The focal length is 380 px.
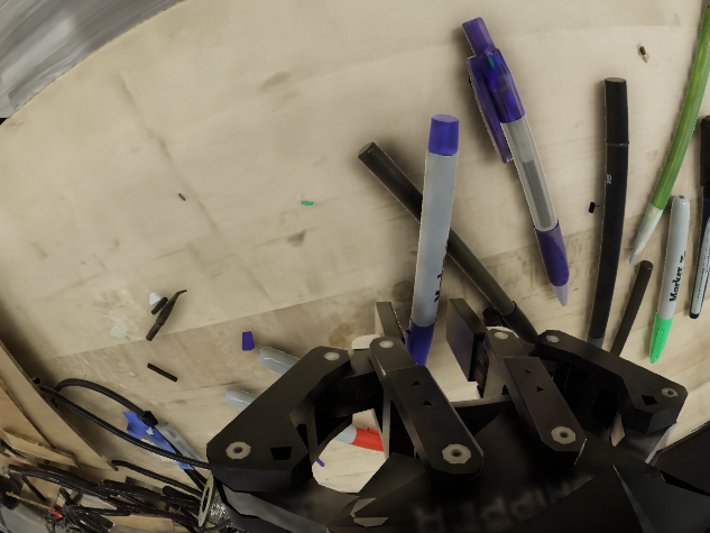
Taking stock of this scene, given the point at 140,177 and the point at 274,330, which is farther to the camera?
the point at 274,330

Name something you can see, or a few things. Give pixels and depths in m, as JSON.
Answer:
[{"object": "purple writing instrument", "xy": [483, 73], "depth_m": 0.111}, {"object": "small cardboard scrap", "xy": [29, 448], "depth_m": 0.209}, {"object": "black pen", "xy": [378, 162], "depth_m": 0.129}, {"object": "marker", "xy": [432, 209], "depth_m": 0.127}]

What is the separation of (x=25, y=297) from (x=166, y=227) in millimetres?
126

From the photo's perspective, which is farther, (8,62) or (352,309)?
(8,62)

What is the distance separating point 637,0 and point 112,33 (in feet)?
4.010

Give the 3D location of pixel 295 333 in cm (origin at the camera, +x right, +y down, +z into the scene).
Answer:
(-2.9, 3.3, 18.5)

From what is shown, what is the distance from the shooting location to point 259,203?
0.475 ft

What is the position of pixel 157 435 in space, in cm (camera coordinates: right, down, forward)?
(-14.8, 12.8, 23.9)

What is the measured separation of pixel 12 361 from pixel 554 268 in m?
0.316

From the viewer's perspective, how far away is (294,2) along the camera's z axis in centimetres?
10.3

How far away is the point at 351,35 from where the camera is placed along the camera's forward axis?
111 millimetres

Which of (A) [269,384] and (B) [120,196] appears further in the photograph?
(A) [269,384]

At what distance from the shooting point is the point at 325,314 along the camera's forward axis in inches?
7.02

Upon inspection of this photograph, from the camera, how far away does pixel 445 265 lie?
0.541ft

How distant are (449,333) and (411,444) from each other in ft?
0.235

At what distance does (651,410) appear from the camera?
0.076 m

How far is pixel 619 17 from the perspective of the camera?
3.98 inches

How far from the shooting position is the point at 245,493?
7.3 cm
